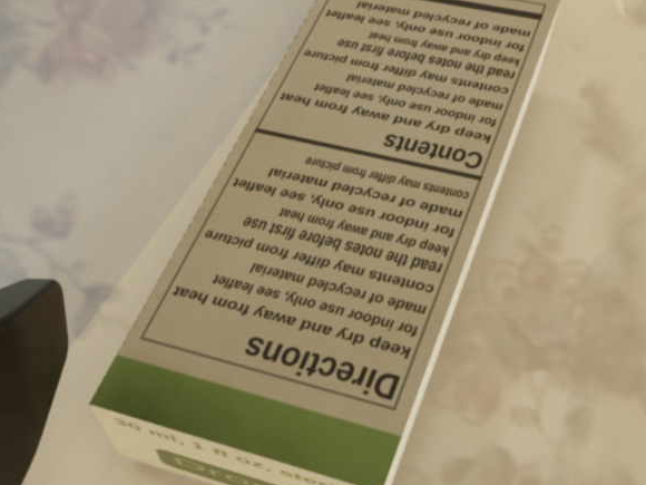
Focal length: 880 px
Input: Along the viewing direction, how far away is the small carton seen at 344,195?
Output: About 14.6 centimeters
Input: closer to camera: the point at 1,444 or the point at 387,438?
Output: The point at 1,444
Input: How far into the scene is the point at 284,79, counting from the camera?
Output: About 16.1 centimeters
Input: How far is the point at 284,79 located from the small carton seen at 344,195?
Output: About 2.9 centimeters
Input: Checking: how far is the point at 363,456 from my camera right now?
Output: About 12.2 centimeters
